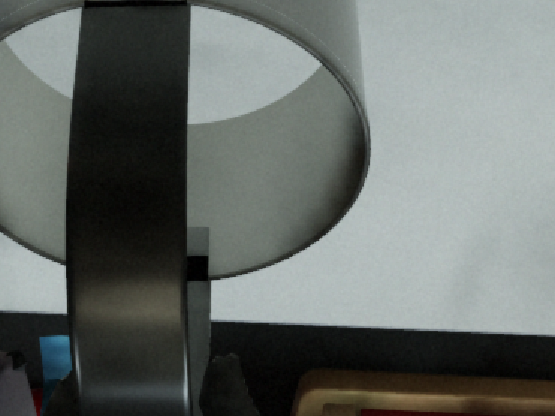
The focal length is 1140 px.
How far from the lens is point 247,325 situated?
342 millimetres

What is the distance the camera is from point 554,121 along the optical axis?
268 mm

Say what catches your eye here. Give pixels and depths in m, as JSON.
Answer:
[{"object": "metal cylinder", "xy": [96, 183], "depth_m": 0.119}]

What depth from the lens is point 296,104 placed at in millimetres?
186

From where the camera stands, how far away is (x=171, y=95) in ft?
0.407

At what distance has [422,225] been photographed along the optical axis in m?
0.296

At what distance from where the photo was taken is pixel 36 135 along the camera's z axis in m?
0.179

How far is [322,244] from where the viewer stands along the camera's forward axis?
0.302 m

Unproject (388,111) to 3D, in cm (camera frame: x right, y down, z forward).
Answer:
(2.5, -2.2, 26.5)

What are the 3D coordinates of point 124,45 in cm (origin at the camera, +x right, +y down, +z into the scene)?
(-1.7, -1.8, 12.8)

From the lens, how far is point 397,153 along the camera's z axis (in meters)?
0.275

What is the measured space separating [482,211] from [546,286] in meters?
0.040

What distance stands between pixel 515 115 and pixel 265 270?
0.082 meters
